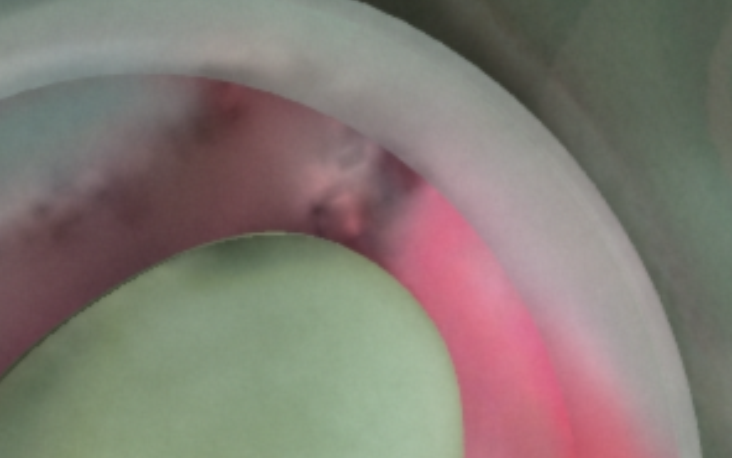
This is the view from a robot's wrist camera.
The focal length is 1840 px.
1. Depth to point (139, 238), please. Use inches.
~8.7 inches
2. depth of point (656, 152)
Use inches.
~8.7 inches
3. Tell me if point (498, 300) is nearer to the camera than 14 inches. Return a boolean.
True
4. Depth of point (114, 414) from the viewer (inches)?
~8.1 inches
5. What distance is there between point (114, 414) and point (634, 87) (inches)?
~2.8 inches
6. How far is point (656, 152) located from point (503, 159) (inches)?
~0.7 inches
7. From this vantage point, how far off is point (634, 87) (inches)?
~8.6 inches
